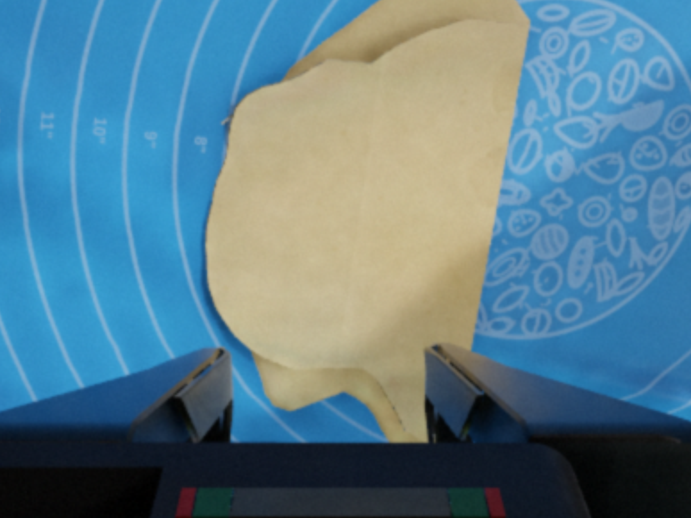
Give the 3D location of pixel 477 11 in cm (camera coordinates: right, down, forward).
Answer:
(3.5, -6.5, 27.5)

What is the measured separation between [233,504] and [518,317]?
209 millimetres

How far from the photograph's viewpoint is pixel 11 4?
9.98 inches

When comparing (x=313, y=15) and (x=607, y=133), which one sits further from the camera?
(x=607, y=133)

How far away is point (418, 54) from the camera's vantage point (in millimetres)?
272

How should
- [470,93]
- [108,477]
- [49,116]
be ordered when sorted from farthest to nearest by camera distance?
[470,93]
[49,116]
[108,477]

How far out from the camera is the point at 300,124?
27.2 cm

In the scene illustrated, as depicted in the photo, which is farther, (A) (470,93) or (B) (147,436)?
(A) (470,93)

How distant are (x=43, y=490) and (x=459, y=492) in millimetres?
45

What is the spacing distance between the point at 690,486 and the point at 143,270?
185 mm

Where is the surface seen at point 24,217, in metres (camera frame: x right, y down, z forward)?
(-0.082, -0.011, 0.268)

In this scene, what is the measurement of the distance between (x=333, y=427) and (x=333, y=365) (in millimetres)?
22

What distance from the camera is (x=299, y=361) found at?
0.961 ft

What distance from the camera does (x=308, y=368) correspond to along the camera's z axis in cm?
29.4

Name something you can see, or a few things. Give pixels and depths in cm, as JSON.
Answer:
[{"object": "flattened dough sheet", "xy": [400, 175], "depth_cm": 28.2}]

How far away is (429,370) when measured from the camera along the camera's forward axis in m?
0.181

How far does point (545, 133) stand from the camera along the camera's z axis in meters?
0.291

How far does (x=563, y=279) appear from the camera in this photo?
0.306m
